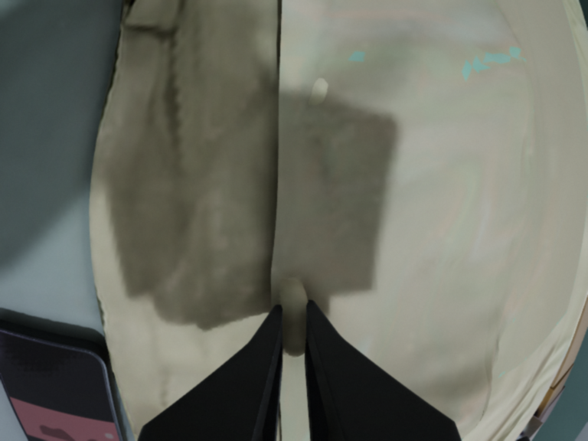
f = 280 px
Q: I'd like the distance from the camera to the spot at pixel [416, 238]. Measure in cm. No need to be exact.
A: About 10 centimetres.
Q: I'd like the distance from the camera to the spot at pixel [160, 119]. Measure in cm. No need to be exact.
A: About 10 centimetres.
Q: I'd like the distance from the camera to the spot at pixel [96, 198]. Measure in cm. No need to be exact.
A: About 9 centimetres.
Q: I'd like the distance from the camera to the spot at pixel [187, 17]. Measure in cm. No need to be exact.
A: About 8 centimetres.
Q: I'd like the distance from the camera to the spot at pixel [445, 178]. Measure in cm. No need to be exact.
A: About 9 centimetres.
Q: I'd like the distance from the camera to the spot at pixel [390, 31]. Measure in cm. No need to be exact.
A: About 9 centimetres.
